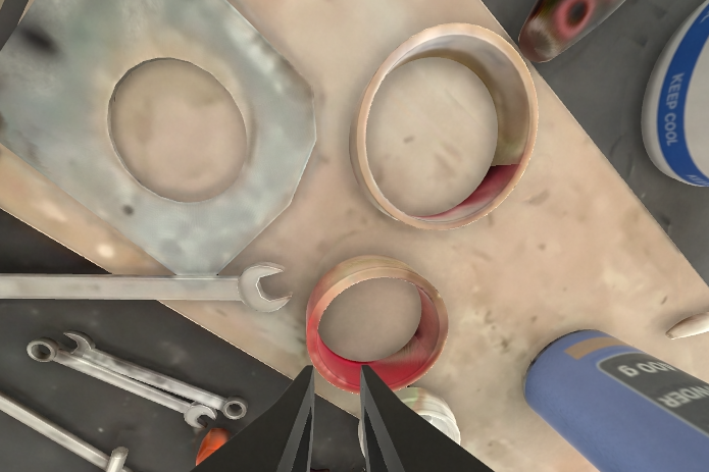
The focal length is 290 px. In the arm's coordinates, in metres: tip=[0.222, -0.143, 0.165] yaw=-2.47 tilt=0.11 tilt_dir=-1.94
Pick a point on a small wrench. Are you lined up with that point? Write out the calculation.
Small wrench: pixel (115, 377)
Spot straight below the gripper: (325, 305)
Gap right in the image ≈ -0.130 m
Gap up in the image ≈ -0.043 m
Image right, in the arm's axes = (cos(yaw), sin(yaw)) = (cos(-2.47), sin(-2.47)) = (-0.783, -0.622)
Image up, in the arm's axes = (-sin(yaw), cos(yaw)) = (0.622, -0.783)
Move = gap right * image right + gap up * image up = -0.130 * (-0.783, -0.622) + (-0.043) * (0.622, -0.783) = (0.075, 0.115) m
Goal = tip + move = (0.222, -0.143) + (0.075, 0.115) = (0.297, -0.028) m
Distance to move = sqrt(0.075^2 + 0.115^2) = 0.137 m
Lined up (within 0.02 m)? 0.137 >= 0.02, so no
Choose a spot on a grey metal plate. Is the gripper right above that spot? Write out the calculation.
Grey metal plate: pixel (63, 54)
Spot straight below the gripper: (325, 305)
Gap right in the image ≈ -0.110 m
Gap up in the image ≈ 0.124 m
Image right, in the arm's axes = (cos(yaw), sin(yaw)) = (cos(-2.47), sin(-2.47)) = (-0.783, -0.622)
Image up, in the arm's axes = (-sin(yaw), cos(yaw)) = (0.622, -0.783)
Move = gap right * image right + gap up * image up = -0.110 * (-0.783, -0.622) + 0.124 * (0.622, -0.783) = (0.163, -0.029) m
Goal = tip + move = (0.222, -0.143) + (0.163, -0.029) = (0.385, -0.172) m
Distance to move = sqrt(0.163^2 + (-0.029)^2) = 0.166 m
Lined up (within 0.02 m)? 0.166 >= 0.02, so no
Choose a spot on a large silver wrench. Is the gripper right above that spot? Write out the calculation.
Large silver wrench: pixel (222, 283)
Spot straight below the gripper: (325, 305)
Gap right in the image ≈ -0.055 m
Gap up in the image ≈ 0.019 m
Image right, in the arm's axes = (cos(yaw), sin(yaw)) = (cos(-2.47), sin(-2.47)) = (-0.783, -0.622)
Image up, in the arm's axes = (-sin(yaw), cos(yaw)) = (0.622, -0.783)
Move = gap right * image right + gap up * image up = -0.055 * (-0.783, -0.622) + 0.019 * (0.622, -0.783) = (0.055, 0.019) m
Goal = tip + move = (0.222, -0.143) + (0.055, 0.019) = (0.277, -0.124) m
Distance to move = sqrt(0.055^2 + 0.019^2) = 0.058 m
Lined up (within 0.02 m)? 0.058 >= 0.02, so no
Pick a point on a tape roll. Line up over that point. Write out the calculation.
Tape roll: pixel (469, 48)
Spot straight below the gripper: (325, 305)
Gap right in the image ≈ 0.065 m
Gap up in the image ≈ 0.126 m
Image right, in the arm's axes = (cos(yaw), sin(yaw)) = (cos(-2.47), sin(-2.47)) = (-0.783, -0.622)
Image up, in the arm's axes = (-sin(yaw), cos(yaw)) = (0.622, -0.783)
Move = gap right * image right + gap up * image up = 0.065 * (-0.783, -0.622) + 0.126 * (0.622, -0.783) = (0.027, -0.139) m
Goal = tip + move = (0.222, -0.143) + (0.027, -0.139) = (0.249, -0.282) m
Distance to move = sqrt(0.027^2 + (-0.139)^2) = 0.142 m
Lined up to begin with (within 0.02 m)? 0.142 >= 0.02, so no
